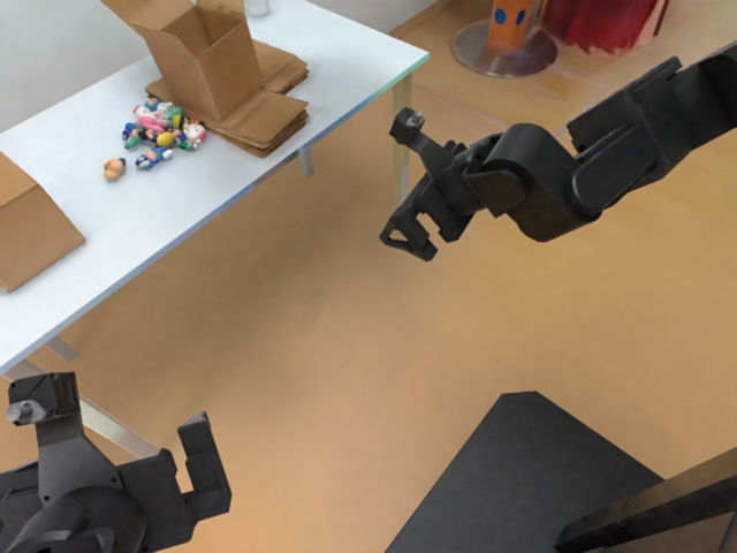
Checking: how far is the surface at (531, 152) from my camera right now? -> 0.432 metres
How far back from the lens is the blue toy figurine located at (153, 159)? -> 1.036 metres
Compute the depth of the surface at (496, 479) in camera coordinates. -> 1.091 metres
Judge whether the surface at (547, 431) lies more than 0.8 metres away from the camera. Yes or no? -> yes
Can you tell how far the surface at (78, 424) is from the camera? -> 0.286 metres
How far is the surface at (477, 543) from me, looking through this camera? -> 1.021 metres
